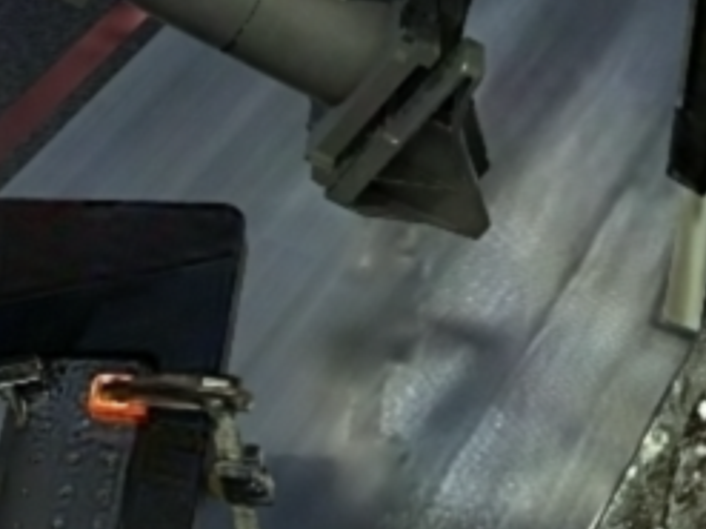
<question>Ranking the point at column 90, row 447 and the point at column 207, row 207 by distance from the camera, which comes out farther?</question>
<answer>the point at column 207, row 207</answer>
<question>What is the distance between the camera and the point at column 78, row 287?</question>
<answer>110.2 cm</answer>
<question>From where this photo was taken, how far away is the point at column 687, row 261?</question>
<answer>188.6 cm</answer>
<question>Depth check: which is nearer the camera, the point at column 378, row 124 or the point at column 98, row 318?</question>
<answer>the point at column 378, row 124</answer>
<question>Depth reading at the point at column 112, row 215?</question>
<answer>114.9 cm</answer>
